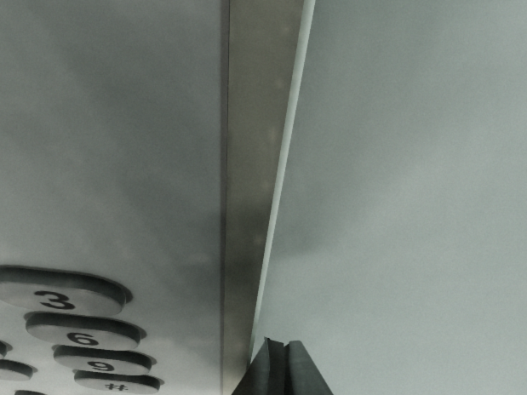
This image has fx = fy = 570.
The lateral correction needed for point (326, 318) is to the right.
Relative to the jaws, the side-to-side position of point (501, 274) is fifty-seven millimetres right.
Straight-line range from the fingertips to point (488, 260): fifty-six millimetres.
